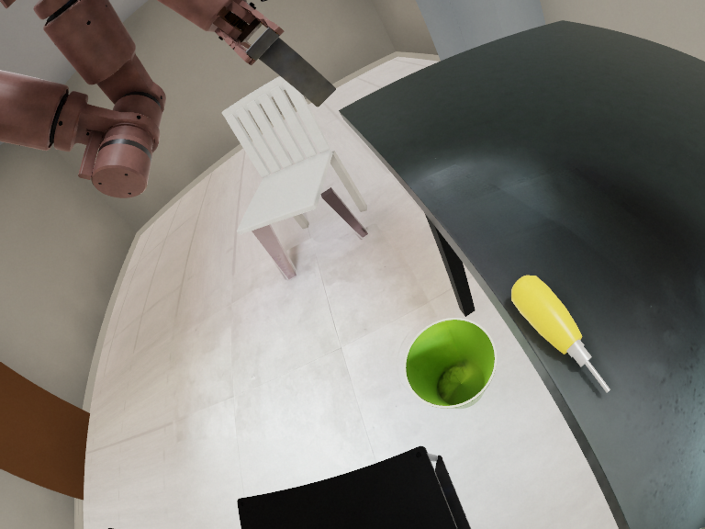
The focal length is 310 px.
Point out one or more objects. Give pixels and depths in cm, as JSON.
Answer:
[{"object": "green waste bin", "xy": [451, 346], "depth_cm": 92.5}, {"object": "chair", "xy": [275, 193], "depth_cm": 140.2}]

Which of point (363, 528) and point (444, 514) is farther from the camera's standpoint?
point (363, 528)

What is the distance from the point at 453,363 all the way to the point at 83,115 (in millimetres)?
1103

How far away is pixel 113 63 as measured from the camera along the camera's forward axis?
0.627 feet

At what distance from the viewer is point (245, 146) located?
1.48 meters

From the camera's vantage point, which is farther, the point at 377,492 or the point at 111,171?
the point at 377,492

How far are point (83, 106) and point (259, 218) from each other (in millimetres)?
1140

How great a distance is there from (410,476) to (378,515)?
11.9 cm

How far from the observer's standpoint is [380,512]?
51.9 centimetres

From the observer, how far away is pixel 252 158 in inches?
60.08

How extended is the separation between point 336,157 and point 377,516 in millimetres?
1457

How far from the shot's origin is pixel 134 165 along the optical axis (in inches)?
9.37

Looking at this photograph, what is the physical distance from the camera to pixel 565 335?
0.15 m

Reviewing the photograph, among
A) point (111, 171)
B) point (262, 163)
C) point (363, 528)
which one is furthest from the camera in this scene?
point (262, 163)

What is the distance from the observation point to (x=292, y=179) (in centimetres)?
141.1

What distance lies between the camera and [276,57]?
178 millimetres

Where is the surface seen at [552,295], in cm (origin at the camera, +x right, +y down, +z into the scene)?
(12.5, 1.9, 16.5)

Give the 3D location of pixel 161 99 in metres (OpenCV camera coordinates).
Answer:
(-0.226, -0.195, 0.278)
